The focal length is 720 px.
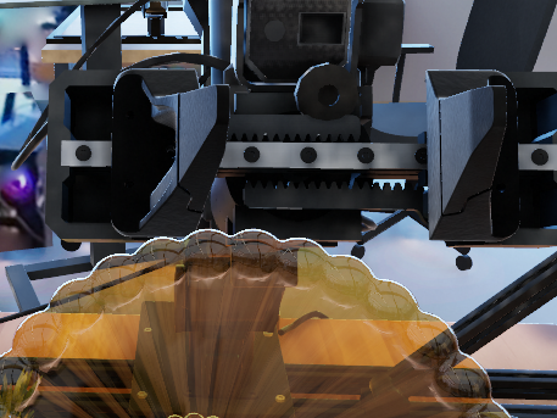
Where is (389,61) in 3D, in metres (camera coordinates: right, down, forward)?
(0.043, -0.059, 0.305)

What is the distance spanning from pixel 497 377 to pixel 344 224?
1.551 feet

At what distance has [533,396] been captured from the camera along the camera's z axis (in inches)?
27.72

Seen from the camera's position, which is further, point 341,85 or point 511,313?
point 511,313

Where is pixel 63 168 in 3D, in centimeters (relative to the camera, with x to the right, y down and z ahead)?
(-7.6, -1.5, 25.0)

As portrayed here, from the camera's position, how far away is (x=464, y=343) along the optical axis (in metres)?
0.618

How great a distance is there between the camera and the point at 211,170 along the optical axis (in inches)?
8.17

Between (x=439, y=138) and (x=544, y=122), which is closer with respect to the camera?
(x=439, y=138)

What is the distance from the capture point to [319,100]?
276 millimetres

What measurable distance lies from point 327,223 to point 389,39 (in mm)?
79

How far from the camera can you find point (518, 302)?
1.974ft

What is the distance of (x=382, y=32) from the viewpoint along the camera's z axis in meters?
0.299

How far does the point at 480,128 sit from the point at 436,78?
6.3cm

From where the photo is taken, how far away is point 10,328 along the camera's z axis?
0.734m

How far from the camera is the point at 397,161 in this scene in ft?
0.873

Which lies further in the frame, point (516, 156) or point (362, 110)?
point (362, 110)

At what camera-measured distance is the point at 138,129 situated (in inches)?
9.69

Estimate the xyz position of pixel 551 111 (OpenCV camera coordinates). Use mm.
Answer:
(96, -35, 282)

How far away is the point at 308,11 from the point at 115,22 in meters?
0.276

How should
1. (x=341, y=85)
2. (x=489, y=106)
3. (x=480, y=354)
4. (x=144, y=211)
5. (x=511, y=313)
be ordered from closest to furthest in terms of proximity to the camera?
(x=489, y=106) < (x=144, y=211) < (x=341, y=85) < (x=511, y=313) < (x=480, y=354)

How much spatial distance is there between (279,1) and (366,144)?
6.8cm

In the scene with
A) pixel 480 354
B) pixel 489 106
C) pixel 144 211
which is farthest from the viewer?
pixel 480 354

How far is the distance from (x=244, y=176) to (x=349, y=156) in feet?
0.130
